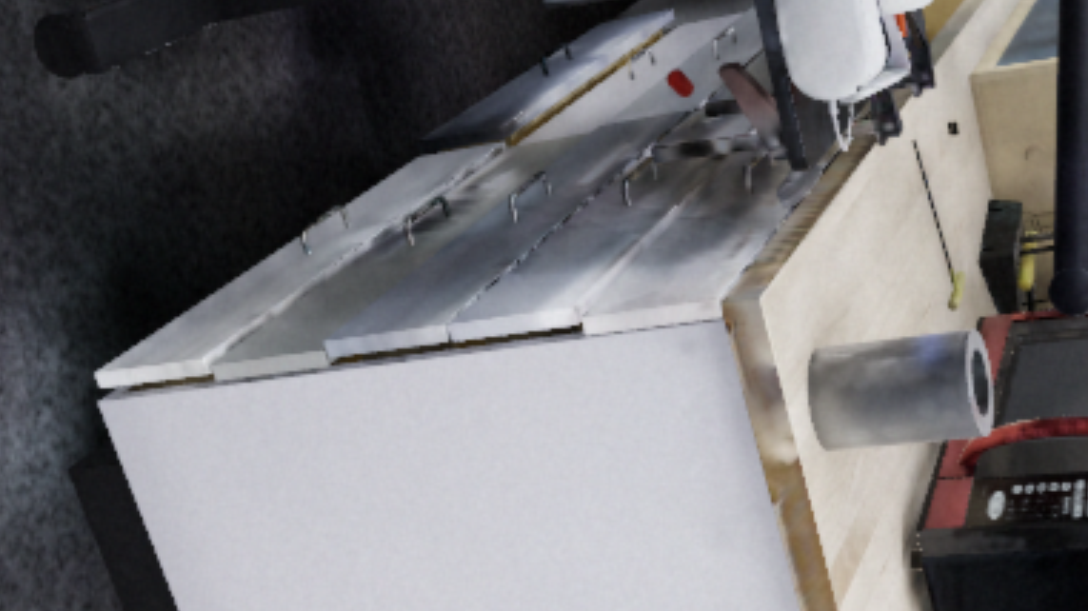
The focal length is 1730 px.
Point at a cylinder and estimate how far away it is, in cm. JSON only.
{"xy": [903, 369], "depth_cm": 159.2}
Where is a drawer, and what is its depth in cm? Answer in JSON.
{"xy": [526, 212], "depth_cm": 202.9}
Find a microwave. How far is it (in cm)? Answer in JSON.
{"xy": [1020, 606], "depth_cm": 182.4}
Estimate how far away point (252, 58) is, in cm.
234.3
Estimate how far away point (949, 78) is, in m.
2.334
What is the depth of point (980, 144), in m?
2.472
